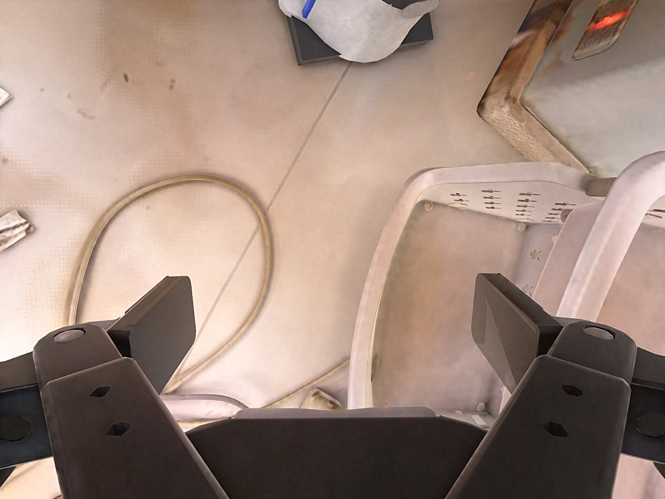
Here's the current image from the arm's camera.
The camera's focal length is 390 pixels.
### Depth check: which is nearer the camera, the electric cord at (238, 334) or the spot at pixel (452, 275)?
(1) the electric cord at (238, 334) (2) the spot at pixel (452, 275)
1

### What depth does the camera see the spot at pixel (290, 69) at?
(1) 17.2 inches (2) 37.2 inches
1

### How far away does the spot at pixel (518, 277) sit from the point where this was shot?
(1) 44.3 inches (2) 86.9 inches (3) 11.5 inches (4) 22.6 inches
4

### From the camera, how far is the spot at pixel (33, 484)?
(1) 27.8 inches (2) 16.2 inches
2

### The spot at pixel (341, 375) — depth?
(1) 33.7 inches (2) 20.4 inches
2

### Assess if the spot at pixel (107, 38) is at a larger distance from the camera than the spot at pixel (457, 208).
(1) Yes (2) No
2

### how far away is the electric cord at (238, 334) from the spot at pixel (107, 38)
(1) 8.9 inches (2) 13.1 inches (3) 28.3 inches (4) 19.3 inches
2

